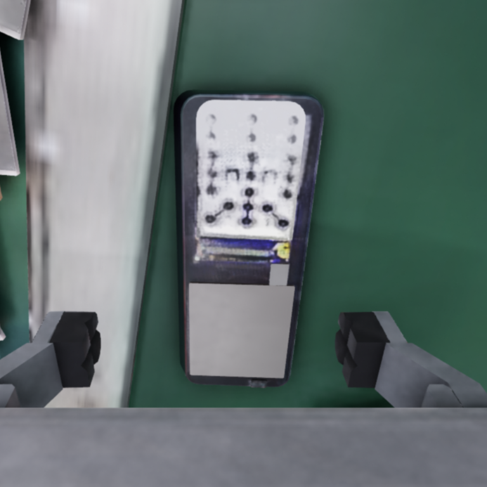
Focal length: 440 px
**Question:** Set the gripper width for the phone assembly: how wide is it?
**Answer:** 0.050 metres

